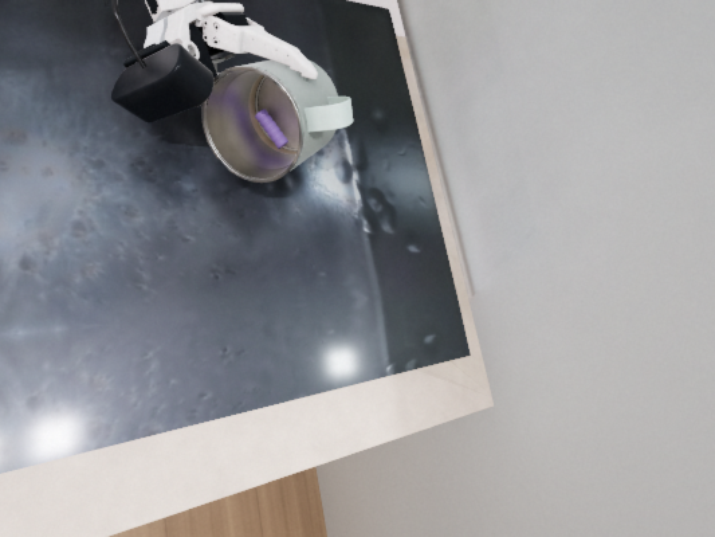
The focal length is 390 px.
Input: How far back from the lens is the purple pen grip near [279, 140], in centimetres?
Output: Around 36.6 cm.
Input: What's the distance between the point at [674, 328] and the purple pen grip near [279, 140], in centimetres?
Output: Around 35.1 cm.
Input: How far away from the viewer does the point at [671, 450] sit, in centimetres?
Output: Around 29.7 cm.
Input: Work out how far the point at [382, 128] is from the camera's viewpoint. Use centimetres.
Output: Around 47.0 cm.
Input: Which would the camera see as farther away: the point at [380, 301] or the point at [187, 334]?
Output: The point at [380, 301].
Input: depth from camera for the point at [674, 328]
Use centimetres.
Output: Around 28.8 cm.
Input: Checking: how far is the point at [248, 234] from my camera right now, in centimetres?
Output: Around 37.0 cm.
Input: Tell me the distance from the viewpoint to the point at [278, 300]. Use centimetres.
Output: Around 36.8 cm.
